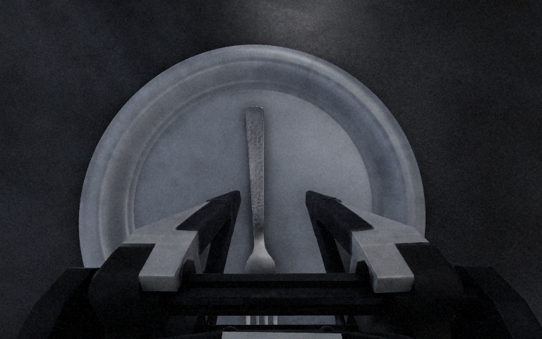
As viewed from the wrist camera, by how much is the silver fork @ (255, 131) above or below the gripper's line? Spell it out. -> up twenty-five millimetres
As viewed from the wrist camera, by how much is the spot at (23, 244) above or below the gripper's line? Spell it out. -> down fifty-two millimetres
As viewed from the wrist camera, by how much is the spot at (55, 4) above or below the gripper's line? Spell it out. -> up one hundred twenty-seven millimetres
What is the depth value of the silver fork @ (255, 131)? Spell it out. -> two hundred seven millimetres
What side-to-side motion aligns the claw with the silver fork @ (255, 131)? Spell it out. -> left fifteen millimetres
In this image, is the spot at (169, 163) less than 210 millimetres from the tips of the fingers? -> yes
